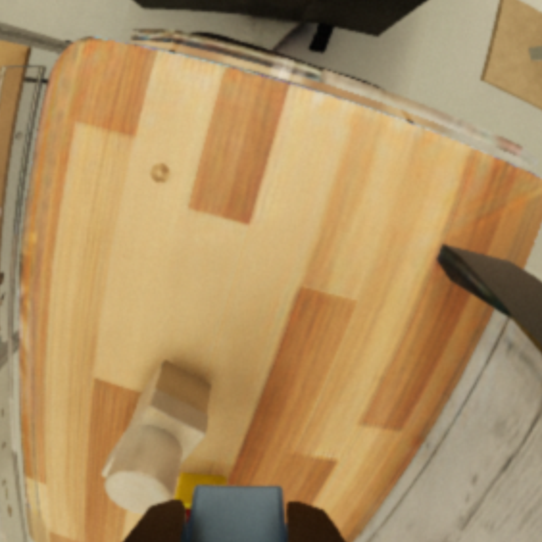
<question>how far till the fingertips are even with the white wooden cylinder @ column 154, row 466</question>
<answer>Still 0.038 m.</answer>
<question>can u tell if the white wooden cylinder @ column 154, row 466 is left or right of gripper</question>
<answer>It's left for the white wooden cylinder @ column 154, row 466.</answer>
